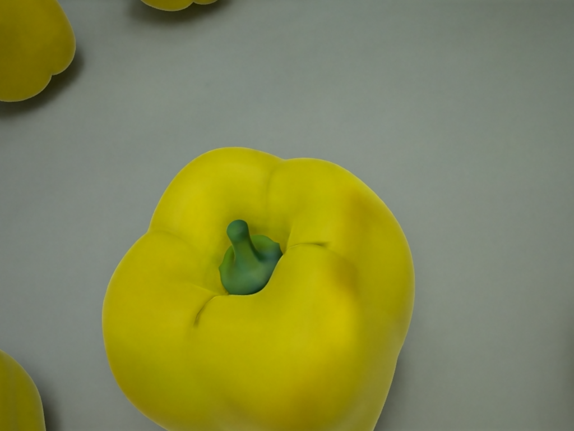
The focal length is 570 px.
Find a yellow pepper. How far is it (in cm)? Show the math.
Location: (260, 265)
Edges: (107, 289), (414, 289)
Span in pixels = 414 - 107 = 307 px
Physical span ≈ 6.9 cm
Distance = focal length × physical span / span in pixels = 570 × 6.9 / 307 = 12.8 cm
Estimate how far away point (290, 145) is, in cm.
25.1
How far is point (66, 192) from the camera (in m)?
0.264
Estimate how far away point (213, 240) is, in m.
0.139
